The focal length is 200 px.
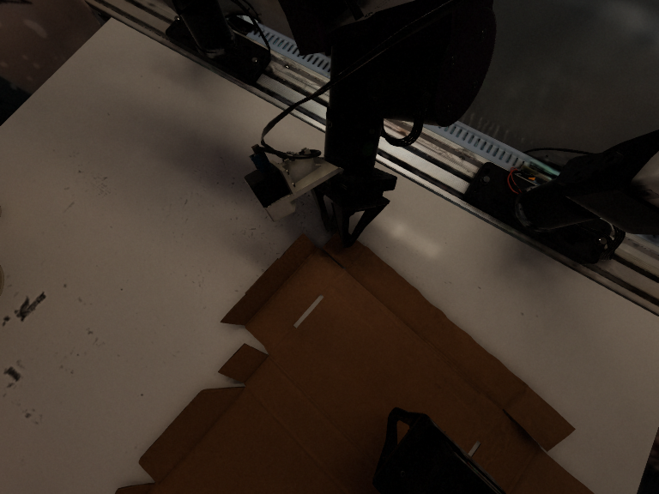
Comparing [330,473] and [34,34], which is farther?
[34,34]

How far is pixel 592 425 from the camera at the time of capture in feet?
0.861

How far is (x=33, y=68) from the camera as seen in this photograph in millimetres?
398

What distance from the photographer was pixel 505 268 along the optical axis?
29.9 centimetres

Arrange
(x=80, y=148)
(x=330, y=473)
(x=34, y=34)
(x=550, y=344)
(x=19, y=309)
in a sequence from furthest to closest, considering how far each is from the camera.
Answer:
1. (x=34, y=34)
2. (x=80, y=148)
3. (x=19, y=309)
4. (x=550, y=344)
5. (x=330, y=473)

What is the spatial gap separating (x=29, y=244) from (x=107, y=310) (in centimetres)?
17.6

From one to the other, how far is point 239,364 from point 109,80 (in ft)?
1.825

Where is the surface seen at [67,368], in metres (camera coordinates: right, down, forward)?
(-0.372, 0.172, 0.285)

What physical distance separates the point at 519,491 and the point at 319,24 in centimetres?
51.6

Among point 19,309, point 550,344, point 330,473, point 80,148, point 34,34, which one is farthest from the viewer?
point 34,34

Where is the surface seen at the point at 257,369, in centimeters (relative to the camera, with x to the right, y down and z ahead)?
(-9.9, 16.8, 27.7)

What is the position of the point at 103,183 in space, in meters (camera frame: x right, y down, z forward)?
(-0.376, -0.105, 0.335)

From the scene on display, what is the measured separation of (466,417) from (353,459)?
0.156 m

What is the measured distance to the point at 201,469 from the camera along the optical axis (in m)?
0.258

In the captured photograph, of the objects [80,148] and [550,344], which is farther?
[80,148]

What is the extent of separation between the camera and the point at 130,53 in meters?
0.382

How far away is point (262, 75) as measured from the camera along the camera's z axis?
0.364m

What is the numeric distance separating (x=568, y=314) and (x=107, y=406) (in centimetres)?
65.6

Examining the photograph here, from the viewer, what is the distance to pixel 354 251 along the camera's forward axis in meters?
0.295

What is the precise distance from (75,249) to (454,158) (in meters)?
0.619

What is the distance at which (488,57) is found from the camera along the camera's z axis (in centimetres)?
13.3

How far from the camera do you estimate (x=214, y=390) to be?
0.257m

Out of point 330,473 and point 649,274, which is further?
point 649,274
